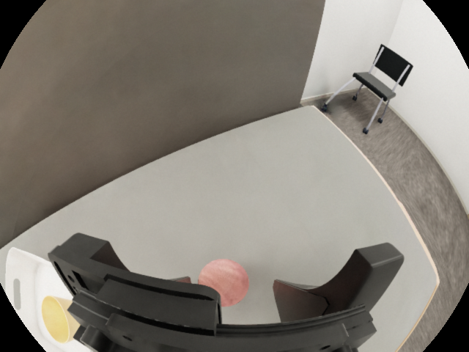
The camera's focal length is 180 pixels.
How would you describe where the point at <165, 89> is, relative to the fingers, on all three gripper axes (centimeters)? Left: 12 centimetres, up: 20 centimetres and forward: 18 centimetres
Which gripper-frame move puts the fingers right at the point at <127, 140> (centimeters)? Left: 21 centimetres, up: 11 centimetres and forward: 19 centimetres
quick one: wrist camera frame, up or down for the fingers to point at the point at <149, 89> Up
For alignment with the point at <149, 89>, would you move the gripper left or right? Left
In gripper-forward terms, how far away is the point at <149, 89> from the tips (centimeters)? 16 centimetres
